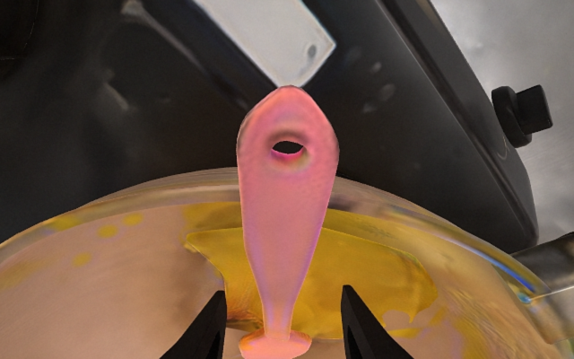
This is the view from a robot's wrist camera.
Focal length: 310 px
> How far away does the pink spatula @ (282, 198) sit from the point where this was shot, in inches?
2.6 inches.
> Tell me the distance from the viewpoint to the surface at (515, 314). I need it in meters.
0.157 meters.
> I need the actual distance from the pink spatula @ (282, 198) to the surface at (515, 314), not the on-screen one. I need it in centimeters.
16.0 centimeters.
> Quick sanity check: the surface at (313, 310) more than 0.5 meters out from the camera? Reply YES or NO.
NO.
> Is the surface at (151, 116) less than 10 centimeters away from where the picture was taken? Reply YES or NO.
NO.
